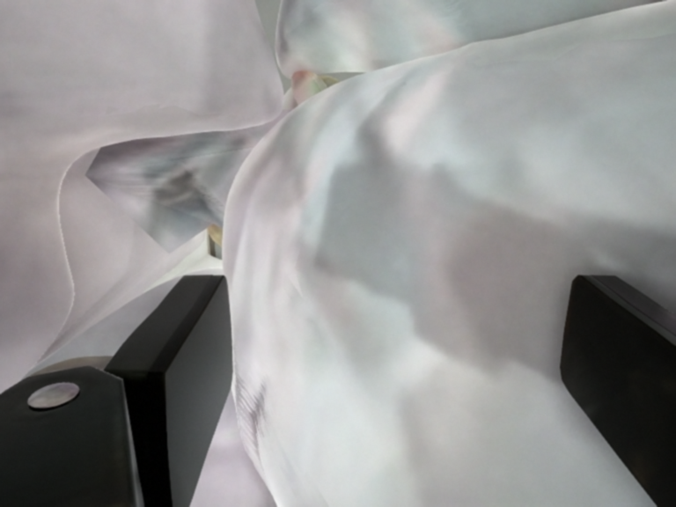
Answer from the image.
measured depth of the surface at 333,415	0.136 metres
the surface at 673,333 distance from viewpoint	0.066 metres
depth reading for the surface at 9,217	0.180 metres
the surface at 525,84 depth estimate	0.118 metres
estimated depth of the surface at 336,403	0.136 metres
range the surface at 9,217 to the surface at 673,333	0.197 metres
distance camera to the surface at 29,170	0.186 metres
distance the surface at 29,170 to the surface at 525,84	0.171 metres
